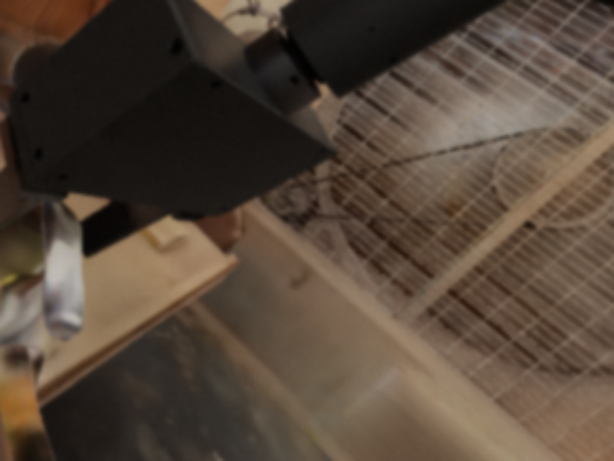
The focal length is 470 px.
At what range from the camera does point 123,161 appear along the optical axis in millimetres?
170

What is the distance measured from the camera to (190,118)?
6.48 inches

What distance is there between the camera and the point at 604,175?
176.0cm

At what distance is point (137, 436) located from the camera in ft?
3.613

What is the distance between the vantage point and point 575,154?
170.5 centimetres

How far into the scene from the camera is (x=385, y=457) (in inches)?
71.02

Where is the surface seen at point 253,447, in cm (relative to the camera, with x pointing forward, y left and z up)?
(145.5, 19.8, -59.3)

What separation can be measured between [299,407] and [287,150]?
166.7 centimetres

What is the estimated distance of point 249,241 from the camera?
1.717 metres

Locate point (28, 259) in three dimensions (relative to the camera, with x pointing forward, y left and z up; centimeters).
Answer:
(23.4, 15.7, -2.0)

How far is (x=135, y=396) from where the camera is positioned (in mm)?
1185

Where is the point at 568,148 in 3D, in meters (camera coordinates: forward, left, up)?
(1.751, -0.685, 0.274)

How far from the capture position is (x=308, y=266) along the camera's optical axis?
1.721 meters
